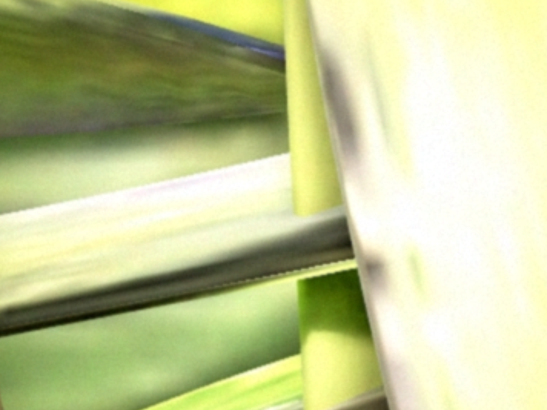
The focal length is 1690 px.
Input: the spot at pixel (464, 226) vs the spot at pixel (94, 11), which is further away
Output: The spot at pixel (94, 11)
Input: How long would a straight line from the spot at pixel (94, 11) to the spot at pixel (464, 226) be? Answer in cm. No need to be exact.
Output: 6 cm
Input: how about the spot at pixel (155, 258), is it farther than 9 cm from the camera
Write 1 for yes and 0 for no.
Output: 1
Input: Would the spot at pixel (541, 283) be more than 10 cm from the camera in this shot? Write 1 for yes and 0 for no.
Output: 1
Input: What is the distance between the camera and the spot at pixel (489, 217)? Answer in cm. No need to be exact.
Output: 16 cm
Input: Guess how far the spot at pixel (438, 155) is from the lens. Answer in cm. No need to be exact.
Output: 16 cm
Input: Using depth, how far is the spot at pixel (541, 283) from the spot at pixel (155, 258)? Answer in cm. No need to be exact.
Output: 4 cm
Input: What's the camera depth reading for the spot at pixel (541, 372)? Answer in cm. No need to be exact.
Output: 16 cm
